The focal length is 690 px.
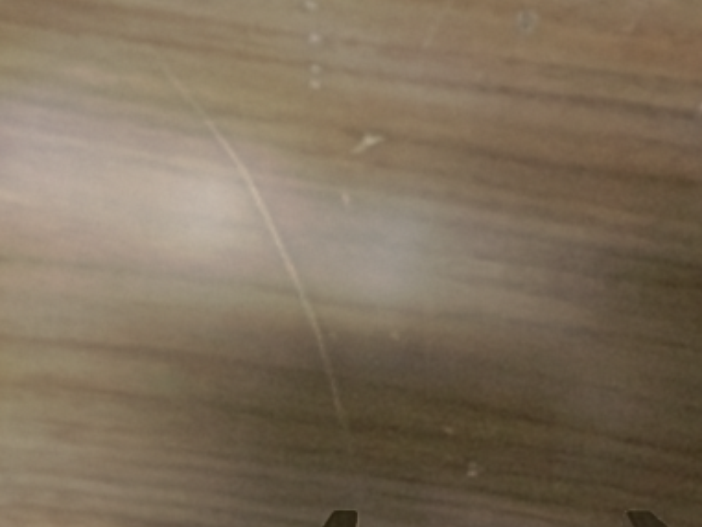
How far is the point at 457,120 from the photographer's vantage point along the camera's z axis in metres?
0.136

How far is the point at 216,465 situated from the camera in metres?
0.153

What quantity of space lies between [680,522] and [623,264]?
5.9cm

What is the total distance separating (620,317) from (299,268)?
6.8 cm

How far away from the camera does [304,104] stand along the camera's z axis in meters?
0.137

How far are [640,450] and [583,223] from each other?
0.168 feet

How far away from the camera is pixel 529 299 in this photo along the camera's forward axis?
14.2 centimetres

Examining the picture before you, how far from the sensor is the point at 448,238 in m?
0.141

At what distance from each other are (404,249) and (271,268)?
1.09 inches

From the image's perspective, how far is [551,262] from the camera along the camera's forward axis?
0.461 feet

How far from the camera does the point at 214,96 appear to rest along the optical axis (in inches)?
5.42

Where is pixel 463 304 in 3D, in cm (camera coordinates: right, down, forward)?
(2.4, 0.8, 14.3)

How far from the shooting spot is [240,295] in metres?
0.145

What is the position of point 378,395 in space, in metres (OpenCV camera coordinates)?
(0.006, 0.027, 0.148)

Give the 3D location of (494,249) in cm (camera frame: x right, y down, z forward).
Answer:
(3.0, -0.3, 14.1)

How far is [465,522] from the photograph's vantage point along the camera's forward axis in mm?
153

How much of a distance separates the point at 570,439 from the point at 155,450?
0.088m
